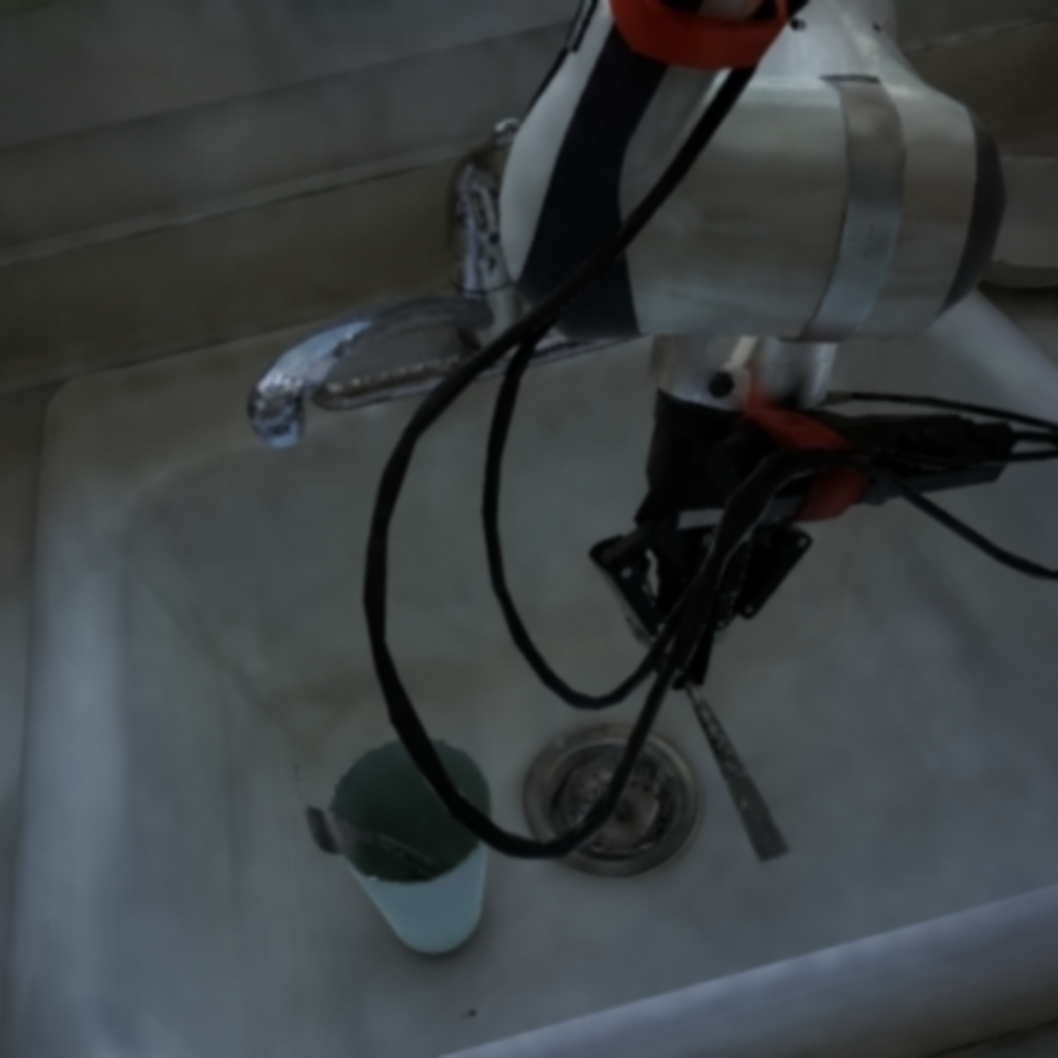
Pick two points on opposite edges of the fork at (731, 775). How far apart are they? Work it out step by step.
Actual size ≈ 10.4 cm
Edge pixels: (683, 685), (776, 859)
Size in the image = √((776 − 683)² + (859 − 685)²) = 197 px
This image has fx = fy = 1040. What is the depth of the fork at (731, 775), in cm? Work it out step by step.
Depth = focal length × actual size ÷ size in the image = 1040 × 10.4 ÷ 197 = 54.9 cm
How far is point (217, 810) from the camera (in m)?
0.64
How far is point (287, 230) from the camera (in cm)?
74.6
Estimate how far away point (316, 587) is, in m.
0.75
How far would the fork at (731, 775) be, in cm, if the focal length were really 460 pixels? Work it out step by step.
Depth = focal length × actual size ÷ size in the image = 460 × 10.4 ÷ 197 = 24.3 cm
